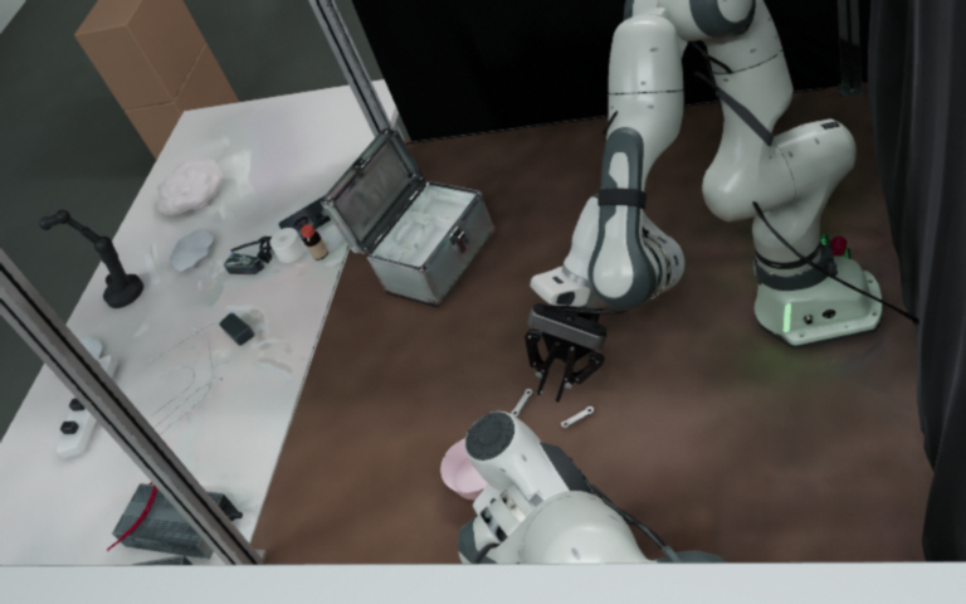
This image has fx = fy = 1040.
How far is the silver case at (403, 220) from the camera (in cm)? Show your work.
True size: about 33.7 cm
Edges: (342, 174), (467, 268)
Size in the image = sqrt((467 - 342)^2 + (268 - 174)^2) = 156 px
Distance = focal length * true size / size in the image = 1040 * 33.7 / 156 = 224.7 cm
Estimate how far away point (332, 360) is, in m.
2.21
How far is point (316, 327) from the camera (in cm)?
229.5
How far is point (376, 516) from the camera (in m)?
1.90
